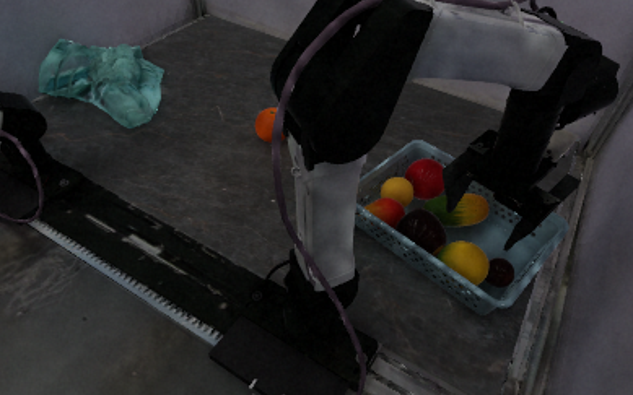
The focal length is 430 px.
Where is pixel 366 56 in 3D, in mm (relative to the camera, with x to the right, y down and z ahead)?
(34, -94, 290)

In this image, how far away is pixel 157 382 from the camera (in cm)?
57.2

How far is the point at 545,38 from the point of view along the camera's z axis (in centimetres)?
37.5

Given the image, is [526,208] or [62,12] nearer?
[526,208]

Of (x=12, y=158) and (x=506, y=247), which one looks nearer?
(x=506, y=247)

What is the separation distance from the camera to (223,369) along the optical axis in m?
0.587

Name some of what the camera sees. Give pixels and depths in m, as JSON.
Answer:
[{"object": "turquoise cloth", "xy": [103, 85], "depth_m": 1.006}]

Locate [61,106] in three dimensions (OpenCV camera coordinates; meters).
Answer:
(-0.589, -0.209, 1.014)

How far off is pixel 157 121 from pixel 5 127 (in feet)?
1.008

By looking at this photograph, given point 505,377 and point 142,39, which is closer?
point 505,377

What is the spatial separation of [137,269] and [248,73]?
63.8 cm

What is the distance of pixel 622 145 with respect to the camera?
0.850 metres

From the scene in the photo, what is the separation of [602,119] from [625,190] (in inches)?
13.46

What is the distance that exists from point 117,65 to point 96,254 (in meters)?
0.527

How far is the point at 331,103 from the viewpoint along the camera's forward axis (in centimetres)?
30.2

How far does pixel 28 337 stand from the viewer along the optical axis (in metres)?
0.611

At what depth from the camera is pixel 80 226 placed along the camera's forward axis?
2.472ft

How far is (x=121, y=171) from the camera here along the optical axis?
866mm
